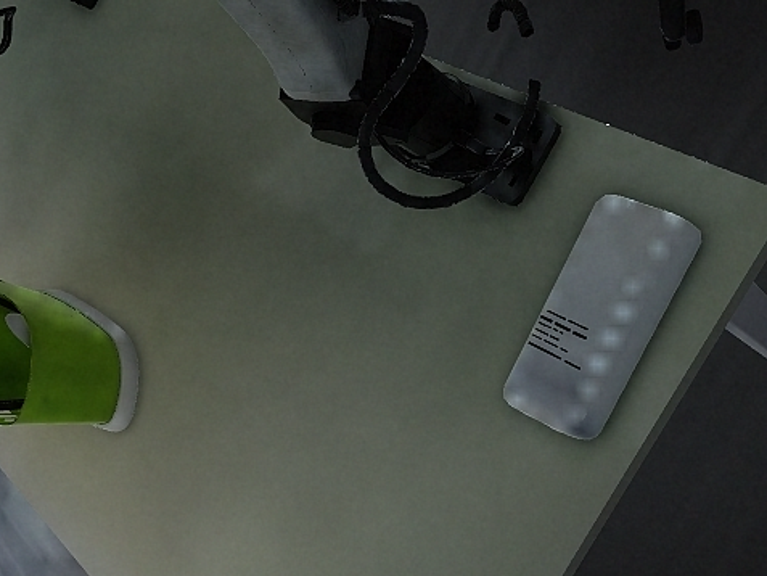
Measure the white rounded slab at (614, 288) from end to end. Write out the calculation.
Real size ≈ 15.9 cm
Edge pixels: (547, 424), (655, 207)
Apparent size = √((655 - 547)² + (424 - 207)²) = 242 px
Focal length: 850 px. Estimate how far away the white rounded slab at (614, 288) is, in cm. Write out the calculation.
Depth = focal length · real size / apparent size = 850 · 15.9 / 242 = 55.8 cm
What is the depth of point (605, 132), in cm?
60.8
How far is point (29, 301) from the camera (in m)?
0.848
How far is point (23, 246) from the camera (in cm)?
103.8
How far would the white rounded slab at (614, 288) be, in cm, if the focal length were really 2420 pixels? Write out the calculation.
Depth = focal length · real size / apparent size = 2420 · 15.9 / 242 = 159.0 cm
